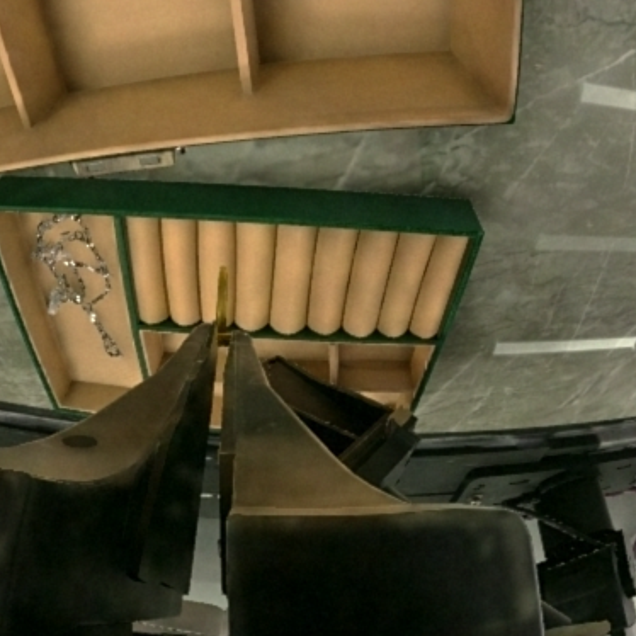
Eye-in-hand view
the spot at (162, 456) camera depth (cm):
7.4
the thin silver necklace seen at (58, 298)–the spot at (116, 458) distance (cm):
20.0
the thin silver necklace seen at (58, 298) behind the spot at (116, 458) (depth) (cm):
17.0
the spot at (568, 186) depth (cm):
21.5
